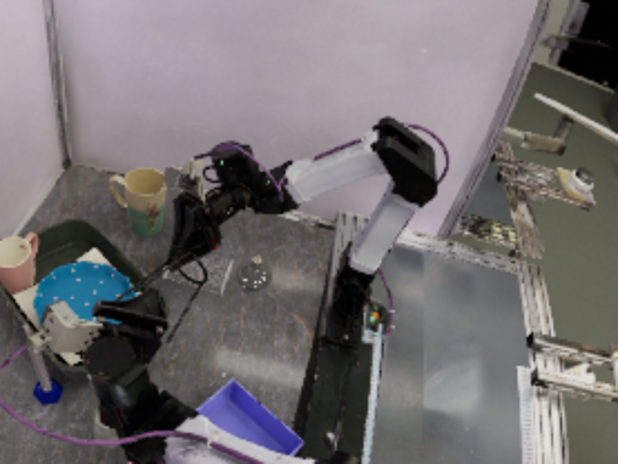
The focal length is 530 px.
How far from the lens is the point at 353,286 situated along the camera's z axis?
101.5 cm

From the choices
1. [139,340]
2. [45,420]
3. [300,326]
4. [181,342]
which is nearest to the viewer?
[139,340]

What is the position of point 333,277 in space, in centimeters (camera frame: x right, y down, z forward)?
(5.6, 10.1, 120.1)

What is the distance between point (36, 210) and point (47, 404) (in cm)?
52.0

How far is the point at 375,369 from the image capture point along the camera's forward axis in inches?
41.60

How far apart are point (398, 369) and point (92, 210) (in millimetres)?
779

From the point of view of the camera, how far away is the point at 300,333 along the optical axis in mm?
1077

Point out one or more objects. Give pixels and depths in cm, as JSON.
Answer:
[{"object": "pink mug", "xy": [12, 257], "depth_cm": 96.2}]

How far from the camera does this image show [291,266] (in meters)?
1.20

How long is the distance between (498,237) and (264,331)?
0.75 m

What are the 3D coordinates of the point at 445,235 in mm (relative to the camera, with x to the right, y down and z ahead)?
(367, 7, 1411)

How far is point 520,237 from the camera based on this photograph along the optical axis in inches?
58.15

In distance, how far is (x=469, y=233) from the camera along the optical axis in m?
1.45

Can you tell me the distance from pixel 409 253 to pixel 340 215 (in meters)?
0.20

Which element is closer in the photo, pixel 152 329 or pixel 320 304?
pixel 152 329

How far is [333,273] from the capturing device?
1.21m

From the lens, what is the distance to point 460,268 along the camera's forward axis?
51.72 inches

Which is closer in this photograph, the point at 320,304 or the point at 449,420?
the point at 449,420
